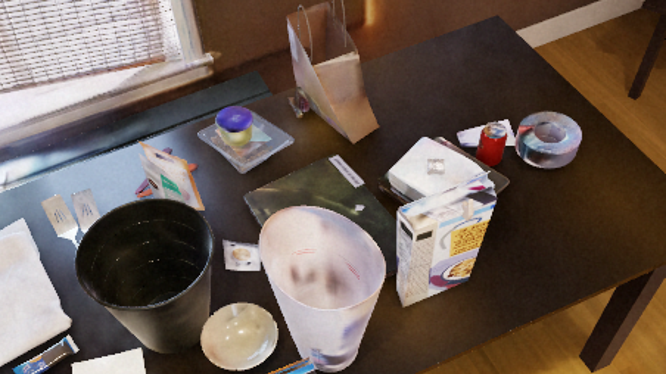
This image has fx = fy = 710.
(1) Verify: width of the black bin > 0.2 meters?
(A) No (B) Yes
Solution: (B) Yes
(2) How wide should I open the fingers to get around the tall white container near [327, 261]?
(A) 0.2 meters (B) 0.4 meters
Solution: (A) 0.2 meters
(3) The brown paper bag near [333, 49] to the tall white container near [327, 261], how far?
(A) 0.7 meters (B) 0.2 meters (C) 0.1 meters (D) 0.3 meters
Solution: (A) 0.7 meters
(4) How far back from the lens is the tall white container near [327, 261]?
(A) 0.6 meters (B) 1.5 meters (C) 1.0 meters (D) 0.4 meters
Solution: (B) 1.5 meters
